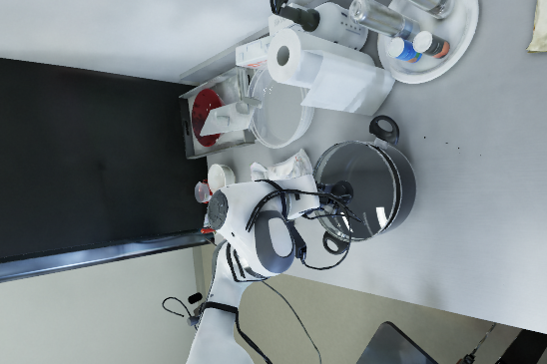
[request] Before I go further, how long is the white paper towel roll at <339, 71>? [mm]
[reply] 316
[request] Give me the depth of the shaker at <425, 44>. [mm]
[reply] 732
